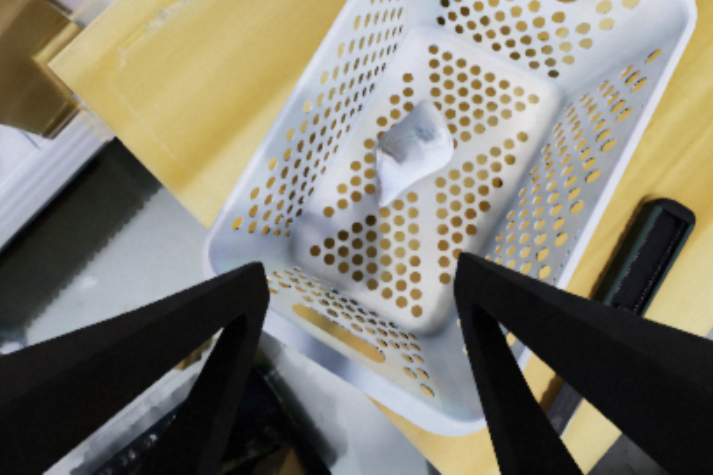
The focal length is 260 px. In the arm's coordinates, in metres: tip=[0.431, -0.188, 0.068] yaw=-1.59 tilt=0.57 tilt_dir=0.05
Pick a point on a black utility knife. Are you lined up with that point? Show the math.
Black utility knife: pixel (663, 248)
Spot straight below the gripper: (374, 256)
Gap right in the image ≈ 0.230 m
Gap up in the image ≈ 0.008 m
Image right, in the arm's axes = (cos(yaw), sin(yaw)) = (cos(-1.59), sin(-1.59)) = (-0.019, -1.000)
Image up, in the arm's axes = (-sin(yaw), cos(yaw)) = (1.000, -0.019)
Move = gap right · image right + gap up · image up = 0.230 · (-0.019, -1.000) + 0.008 · (1.000, -0.019) = (0.004, -0.230) m
New position = tip + move = (0.431, -0.188) + (0.004, -0.230) = (0.435, -0.418) m
Length of the move = √(0.004² + (-0.230)²) = 0.230 m
Lined up (within 0.02 m)? 0.230 ≥ 0.02, so no
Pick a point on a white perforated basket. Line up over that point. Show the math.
White perforated basket: pixel (384, 382)
Spot straight below the gripper: (374, 256)
Gap right in the image ≈ 0.008 m
Gap up in the image ≈ -0.060 m
Image right, in the arm's axes = (cos(yaw), sin(yaw)) = (cos(-1.59), sin(-1.59)) = (-0.019, -1.000)
Image up, in the arm's axes = (-sin(yaw), cos(yaw)) = (1.000, -0.019)
Move = gap right · image right + gap up · image up = 0.008 · (-0.019, -1.000) + (-0.060) · (1.000, -0.019) = (-0.060, -0.007) m
New position = tip + move = (0.431, -0.188) + (-0.060, -0.007) = (0.371, -0.195) m
Length of the move = √((-0.060)² + (-0.007)²) = 0.060 m
Lined up to begin with (within 0.02 m)? 0.060 ≥ 0.02, so no
